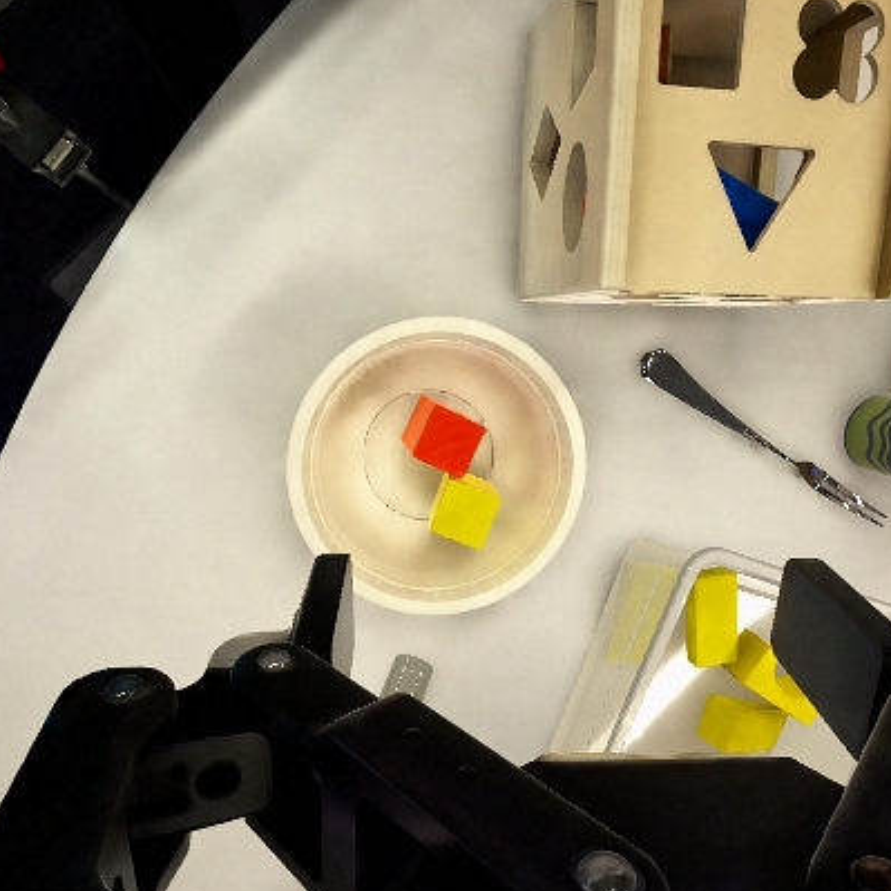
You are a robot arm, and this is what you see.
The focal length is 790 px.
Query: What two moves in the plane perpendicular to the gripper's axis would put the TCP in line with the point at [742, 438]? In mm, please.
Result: right by 169; down by 65
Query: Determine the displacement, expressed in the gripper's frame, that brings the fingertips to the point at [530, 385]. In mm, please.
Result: right by 27; down by 16; forward by 254
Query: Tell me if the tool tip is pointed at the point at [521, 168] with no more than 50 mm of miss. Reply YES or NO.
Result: NO.
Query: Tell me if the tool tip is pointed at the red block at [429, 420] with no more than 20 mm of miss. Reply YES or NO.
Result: NO.
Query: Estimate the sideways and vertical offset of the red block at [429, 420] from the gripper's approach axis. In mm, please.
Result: left by 26; down by 27
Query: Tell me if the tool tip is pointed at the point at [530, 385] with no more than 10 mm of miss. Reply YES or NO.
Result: NO.
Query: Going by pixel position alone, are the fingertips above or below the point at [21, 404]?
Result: Below.
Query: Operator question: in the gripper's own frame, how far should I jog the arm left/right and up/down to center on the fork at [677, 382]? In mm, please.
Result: right by 124; down by 28
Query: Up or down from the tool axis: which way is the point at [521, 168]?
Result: up
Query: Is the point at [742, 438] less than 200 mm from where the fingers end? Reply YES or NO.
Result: NO.
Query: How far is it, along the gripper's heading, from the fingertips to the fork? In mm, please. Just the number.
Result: 312
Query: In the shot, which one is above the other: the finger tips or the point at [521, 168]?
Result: The point at [521, 168].
